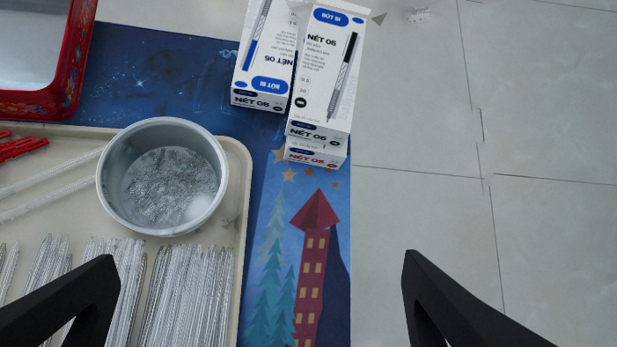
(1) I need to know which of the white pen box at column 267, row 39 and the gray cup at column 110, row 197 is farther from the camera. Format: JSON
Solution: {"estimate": "white pen box"}
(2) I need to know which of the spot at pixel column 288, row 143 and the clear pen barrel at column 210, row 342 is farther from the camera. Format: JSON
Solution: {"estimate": "spot at pixel column 288, row 143"}
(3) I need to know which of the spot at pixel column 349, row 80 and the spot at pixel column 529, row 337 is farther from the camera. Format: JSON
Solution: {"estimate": "spot at pixel column 349, row 80"}
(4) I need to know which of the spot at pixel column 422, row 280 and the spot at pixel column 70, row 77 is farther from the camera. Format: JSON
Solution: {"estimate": "spot at pixel column 70, row 77"}
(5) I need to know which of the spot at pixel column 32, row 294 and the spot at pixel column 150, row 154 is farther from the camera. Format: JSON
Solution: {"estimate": "spot at pixel column 150, row 154"}
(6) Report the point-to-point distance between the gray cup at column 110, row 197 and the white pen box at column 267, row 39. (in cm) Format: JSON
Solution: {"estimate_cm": 24.6}
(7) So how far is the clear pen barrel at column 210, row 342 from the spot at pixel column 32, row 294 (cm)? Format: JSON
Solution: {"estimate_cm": 28.9}
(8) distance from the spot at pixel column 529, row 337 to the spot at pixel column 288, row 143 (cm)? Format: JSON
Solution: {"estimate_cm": 37.0}
